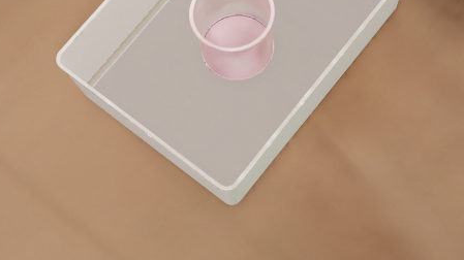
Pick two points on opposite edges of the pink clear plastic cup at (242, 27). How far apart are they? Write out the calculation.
Actual span ≈ 8.6 cm
Endpoints: (191, 27), (272, 27)
Span in pixels = 272 − 191 = 81 px
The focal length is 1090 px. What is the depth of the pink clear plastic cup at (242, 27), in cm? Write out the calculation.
Depth = focal length × actual span ÷ span in pixels = 1090 × 8.6 ÷ 81 = 115.7 cm
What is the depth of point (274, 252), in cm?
113.6
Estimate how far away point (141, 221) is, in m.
1.171
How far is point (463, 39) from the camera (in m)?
1.202
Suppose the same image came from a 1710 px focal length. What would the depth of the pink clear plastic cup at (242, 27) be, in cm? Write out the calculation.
Depth = focal length × actual span ÷ span in pixels = 1710 × 8.6 ÷ 81 = 181.6 cm
